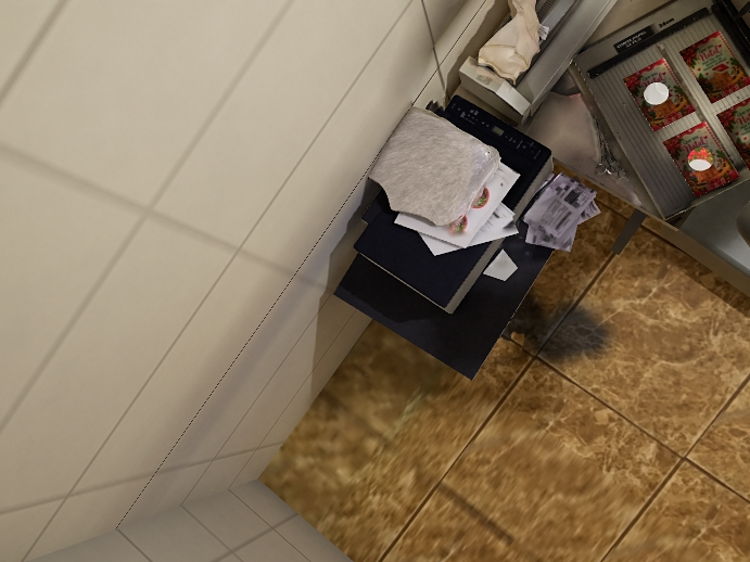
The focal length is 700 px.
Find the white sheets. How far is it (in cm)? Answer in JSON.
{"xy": [483, 217], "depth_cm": 162.1}
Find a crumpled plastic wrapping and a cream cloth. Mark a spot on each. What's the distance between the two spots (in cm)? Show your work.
Crumpled plastic wrapping: pixel (454, 163), depth ≈ 155.3 cm
Cream cloth: pixel (519, 41), depth ≈ 160.3 cm
Difference across the image ≈ 32.9 cm
Depth difference = 160.3 − 155.3 = 5.0 cm
Straight-line distance = √(difference across the image² + depth difference²) = √(32.9² + 5.0²) = 33.3 cm
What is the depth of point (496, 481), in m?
2.452
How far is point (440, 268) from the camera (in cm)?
165.5
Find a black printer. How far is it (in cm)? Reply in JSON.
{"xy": [403, 250], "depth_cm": 168.2}
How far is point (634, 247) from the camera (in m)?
2.403
